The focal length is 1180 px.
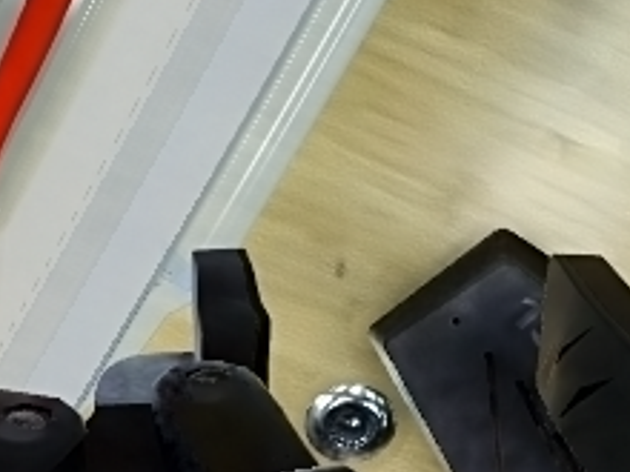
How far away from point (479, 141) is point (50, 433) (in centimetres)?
28.3

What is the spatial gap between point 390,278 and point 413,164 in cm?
4.1

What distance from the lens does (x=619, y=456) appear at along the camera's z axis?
0.145 metres

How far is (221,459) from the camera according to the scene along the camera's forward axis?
10.9cm

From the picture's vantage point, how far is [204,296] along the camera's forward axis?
0.148 m

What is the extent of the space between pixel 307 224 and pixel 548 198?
7.7 centimetres

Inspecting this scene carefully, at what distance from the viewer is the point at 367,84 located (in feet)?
1.204

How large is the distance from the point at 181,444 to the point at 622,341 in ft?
0.193

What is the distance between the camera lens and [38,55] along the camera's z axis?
338 millimetres

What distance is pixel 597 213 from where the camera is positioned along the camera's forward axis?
392mm

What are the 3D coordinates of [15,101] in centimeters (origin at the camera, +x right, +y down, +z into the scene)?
(-8.9, -4.0, 34.5)

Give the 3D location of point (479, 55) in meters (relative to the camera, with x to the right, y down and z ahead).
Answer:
(0.050, -0.056, 0.366)

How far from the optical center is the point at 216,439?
111 mm

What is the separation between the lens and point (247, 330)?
0.453 feet

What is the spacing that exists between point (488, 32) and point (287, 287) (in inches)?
4.15

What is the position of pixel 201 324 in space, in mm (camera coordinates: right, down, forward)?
(-13, 10, 140)

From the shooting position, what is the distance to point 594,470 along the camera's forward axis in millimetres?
154
